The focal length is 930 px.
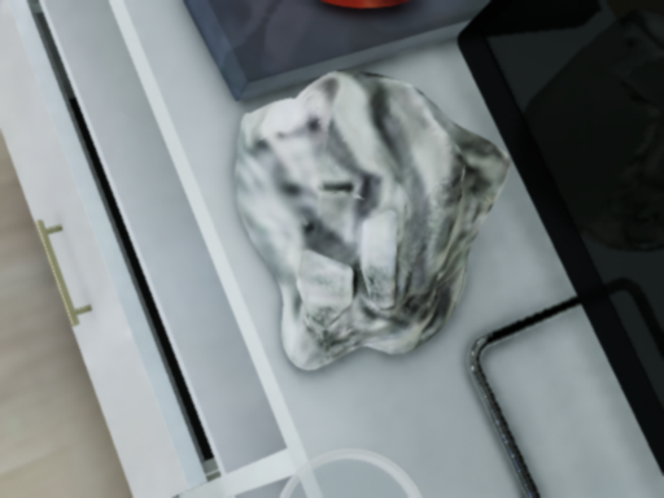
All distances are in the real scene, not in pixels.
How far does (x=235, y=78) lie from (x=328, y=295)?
194 millimetres

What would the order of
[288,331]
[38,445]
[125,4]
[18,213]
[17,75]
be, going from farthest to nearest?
[18,213] > [38,445] > [17,75] > [125,4] > [288,331]

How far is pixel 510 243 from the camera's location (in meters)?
0.795

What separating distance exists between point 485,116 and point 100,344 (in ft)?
1.612

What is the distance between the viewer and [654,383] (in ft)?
2.331

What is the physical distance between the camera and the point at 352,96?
65.2 centimetres

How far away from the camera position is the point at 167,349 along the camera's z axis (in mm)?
1154

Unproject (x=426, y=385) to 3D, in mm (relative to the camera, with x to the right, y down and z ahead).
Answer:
(73, 106, 721)

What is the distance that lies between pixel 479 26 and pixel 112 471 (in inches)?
30.00

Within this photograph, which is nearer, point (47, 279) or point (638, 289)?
point (638, 289)

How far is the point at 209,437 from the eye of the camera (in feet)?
2.848

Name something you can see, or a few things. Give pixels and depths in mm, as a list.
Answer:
- patterned cloth (345,156): 644 mm

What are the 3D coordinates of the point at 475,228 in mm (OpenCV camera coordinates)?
(108, -15, 703)

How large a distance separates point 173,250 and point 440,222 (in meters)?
0.352

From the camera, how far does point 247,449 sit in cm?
87.2

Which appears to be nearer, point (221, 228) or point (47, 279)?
point (221, 228)

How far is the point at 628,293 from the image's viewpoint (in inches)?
27.87

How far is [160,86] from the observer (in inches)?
28.42
